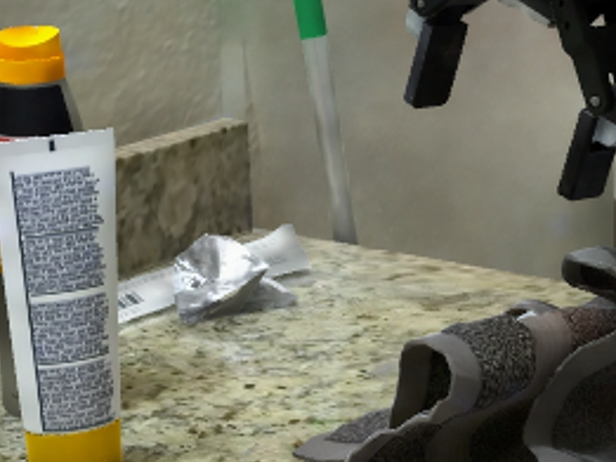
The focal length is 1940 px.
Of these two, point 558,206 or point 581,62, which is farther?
point 558,206

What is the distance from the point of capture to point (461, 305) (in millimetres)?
1145

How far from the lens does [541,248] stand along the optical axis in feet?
5.496

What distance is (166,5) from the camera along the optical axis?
4.104ft

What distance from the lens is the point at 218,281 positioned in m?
1.142

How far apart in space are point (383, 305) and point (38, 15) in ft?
0.881

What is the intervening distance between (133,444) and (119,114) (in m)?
0.335

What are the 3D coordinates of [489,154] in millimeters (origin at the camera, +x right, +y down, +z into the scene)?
(149, -63, 1587)

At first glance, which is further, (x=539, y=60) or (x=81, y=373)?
(x=539, y=60)

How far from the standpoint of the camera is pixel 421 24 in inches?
31.65

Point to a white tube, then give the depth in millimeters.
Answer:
(41,229), 874 millimeters

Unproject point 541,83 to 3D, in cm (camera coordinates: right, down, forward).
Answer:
(19.8, -12.5, 163.8)

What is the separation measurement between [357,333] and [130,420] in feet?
0.566

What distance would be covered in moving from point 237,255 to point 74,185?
281 mm

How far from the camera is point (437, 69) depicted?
809 mm

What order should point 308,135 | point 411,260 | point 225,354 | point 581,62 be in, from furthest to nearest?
point 308,135 > point 411,260 > point 225,354 > point 581,62

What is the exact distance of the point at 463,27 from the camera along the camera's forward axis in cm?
80.8

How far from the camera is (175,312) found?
45.31 inches
